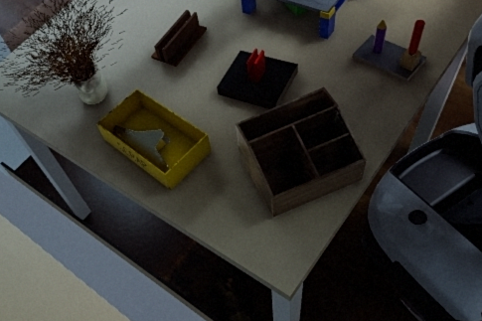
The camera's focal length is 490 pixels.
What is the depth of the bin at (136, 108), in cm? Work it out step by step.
True span: about 14.0 cm
Edges: (135, 161), (173, 112)
Apparent span = sqrt((173 - 135)^2 + (161 - 112)^2) = 62 px
Depth = focal length * true span / apparent span = 490 * 14.0 / 62 = 110.6 cm
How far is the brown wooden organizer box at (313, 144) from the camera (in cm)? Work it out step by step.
True span: about 21.4 cm
Edges: (248, 172), (350, 129)
Apparent span = sqrt((350 - 248)^2 + (172 - 129)^2) = 111 px
Depth = focal length * true span / apparent span = 490 * 21.4 / 111 = 94.5 cm
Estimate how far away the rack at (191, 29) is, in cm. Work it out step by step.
True span: about 15.6 cm
Edges: (161, 61), (197, 17)
Apparent span = sqrt((197 - 161)^2 + (61 - 17)^2) = 57 px
Depth = focal length * true span / apparent span = 490 * 15.6 / 57 = 134.1 cm
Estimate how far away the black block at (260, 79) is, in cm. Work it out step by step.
True span: about 15.6 cm
Edges: (229, 67), (287, 90)
Apparent span = sqrt((287 - 229)^2 + (90 - 67)^2) = 62 px
Depth = focal length * true span / apparent span = 490 * 15.6 / 62 = 123.3 cm
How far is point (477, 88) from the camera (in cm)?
100.3
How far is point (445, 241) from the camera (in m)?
1.275
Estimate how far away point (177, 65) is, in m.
1.255
